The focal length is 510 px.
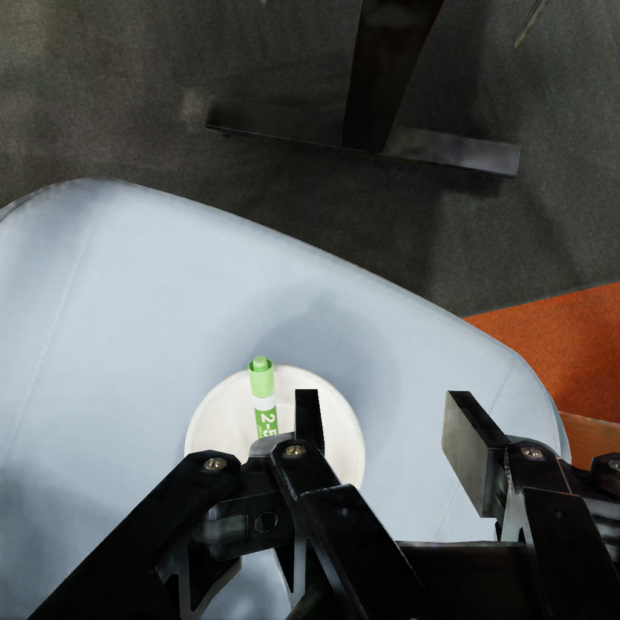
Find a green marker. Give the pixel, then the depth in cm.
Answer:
(262, 419), 36.9 cm

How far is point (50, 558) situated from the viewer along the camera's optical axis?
0.426m

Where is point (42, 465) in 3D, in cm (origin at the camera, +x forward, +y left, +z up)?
(42.4, 22.2, -12.9)

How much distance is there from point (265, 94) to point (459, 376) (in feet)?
2.760

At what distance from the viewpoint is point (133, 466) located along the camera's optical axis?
429 millimetres

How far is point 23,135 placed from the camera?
1.057 m

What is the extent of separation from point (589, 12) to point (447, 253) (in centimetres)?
58.9

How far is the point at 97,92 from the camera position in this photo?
1.061 meters

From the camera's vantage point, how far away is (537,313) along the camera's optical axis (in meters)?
1.039

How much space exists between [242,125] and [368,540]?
98.9 cm

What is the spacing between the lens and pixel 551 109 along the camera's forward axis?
3.468 ft

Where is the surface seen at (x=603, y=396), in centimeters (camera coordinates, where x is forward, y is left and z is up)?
(103.2, -59.2, -17.4)

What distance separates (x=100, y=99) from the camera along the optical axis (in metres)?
1.060

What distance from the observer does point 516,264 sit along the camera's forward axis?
104.4 centimetres

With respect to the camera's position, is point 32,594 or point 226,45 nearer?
point 32,594

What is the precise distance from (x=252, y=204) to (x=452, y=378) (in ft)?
2.381

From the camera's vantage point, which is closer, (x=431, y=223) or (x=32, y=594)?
(x=32, y=594)
